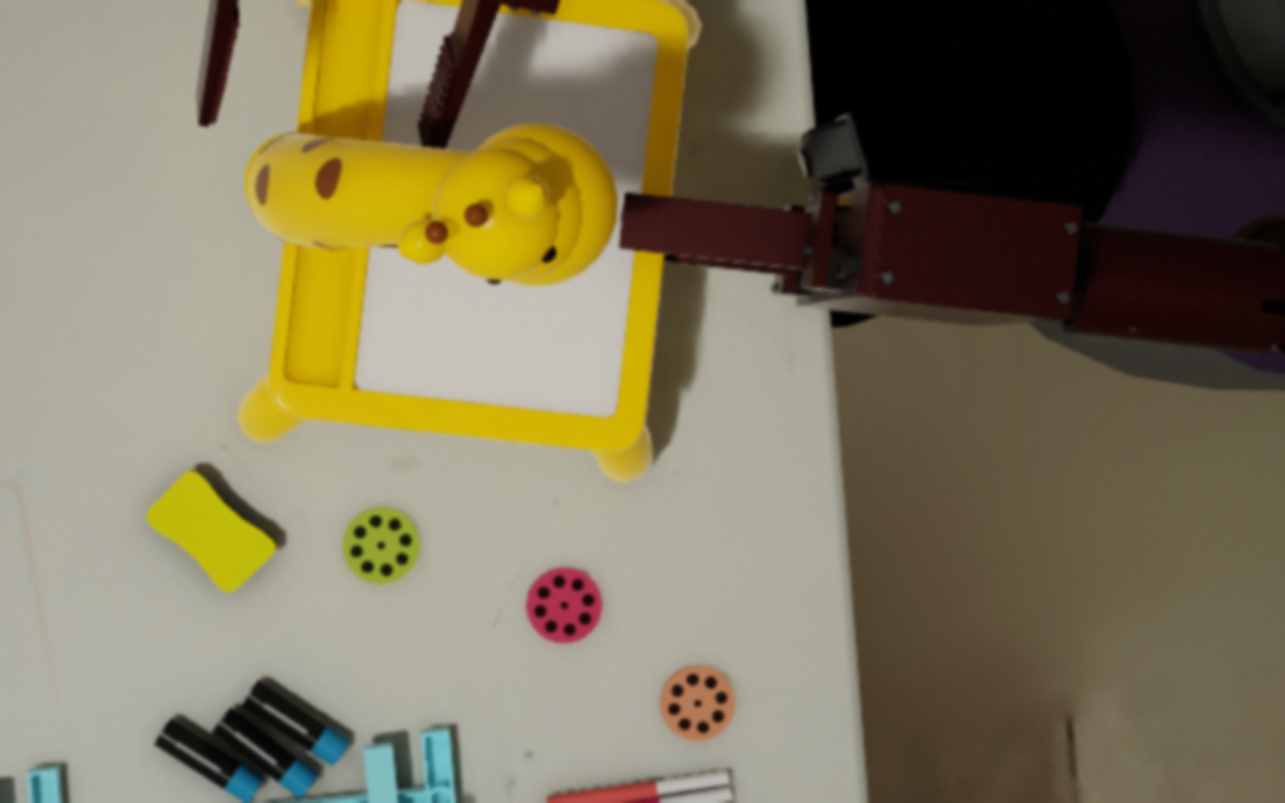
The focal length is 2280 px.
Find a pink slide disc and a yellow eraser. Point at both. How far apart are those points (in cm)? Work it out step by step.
Pink slide disc: pixel (561, 599), depth ≈ 102.0 cm
Yellow eraser: pixel (225, 539), depth ≈ 98.9 cm
Difference in the image plane ≈ 14.7 cm
Depth difference = 102.0 − 98.9 = 3.1 cm
Distance = √(difference in the image plane² + depth difference²) = √(14.7² + 3.1²) = 15.0 cm
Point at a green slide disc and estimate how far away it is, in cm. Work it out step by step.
Pixel: (376, 557)
Edges: (343, 546), (419, 546)
Apparent size = 419 − 343 = 76 px
Actual size ≈ 3.3 cm
Depth = focal length × actual size ÷ apparent size = 2280 × 3.3 ÷ 76 = 99.0 cm
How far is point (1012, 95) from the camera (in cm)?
138.7
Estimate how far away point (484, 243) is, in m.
0.740
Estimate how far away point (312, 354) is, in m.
0.924
